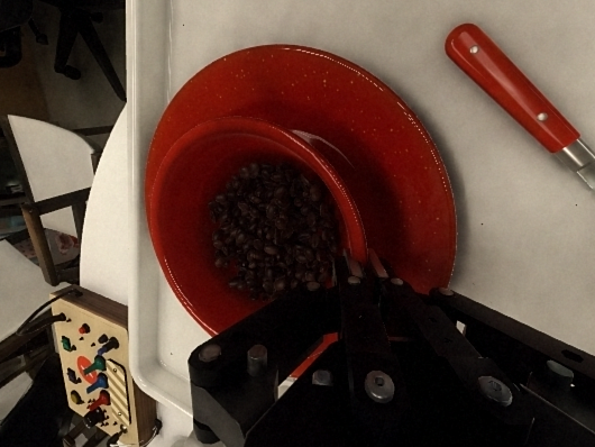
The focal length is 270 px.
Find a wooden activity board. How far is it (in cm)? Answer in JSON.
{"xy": [95, 348], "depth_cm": 34.1}
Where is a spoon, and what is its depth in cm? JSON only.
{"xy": [506, 80], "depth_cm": 14.5}
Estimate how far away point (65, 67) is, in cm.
129.9
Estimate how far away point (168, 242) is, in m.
0.210
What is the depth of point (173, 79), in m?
0.240
